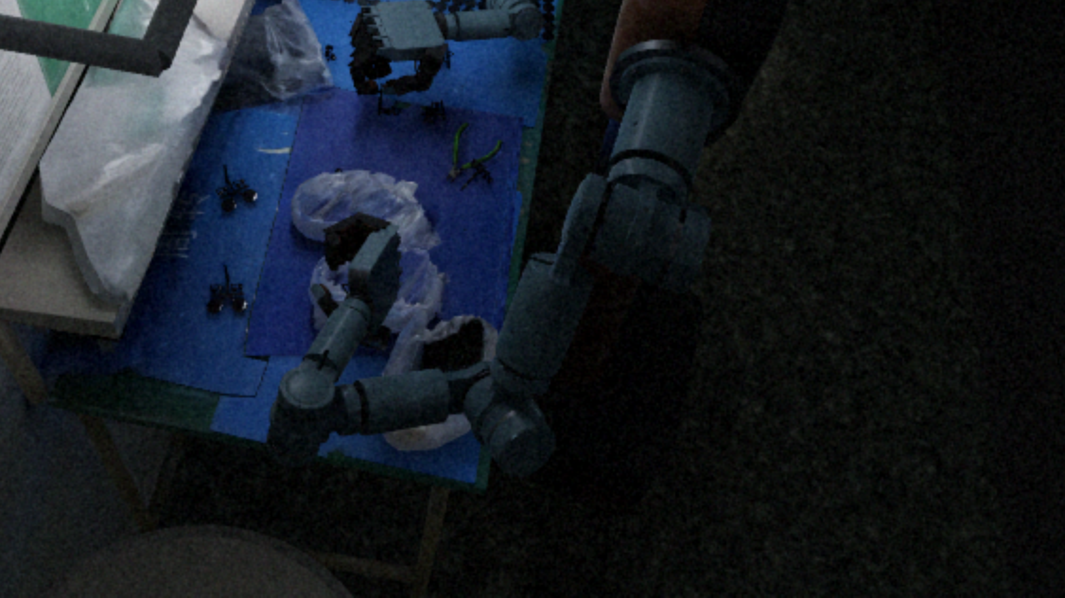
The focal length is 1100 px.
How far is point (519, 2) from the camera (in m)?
1.826
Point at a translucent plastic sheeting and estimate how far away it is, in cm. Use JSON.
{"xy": [112, 137], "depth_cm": 131.6}
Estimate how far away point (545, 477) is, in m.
2.363
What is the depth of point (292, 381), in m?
1.232
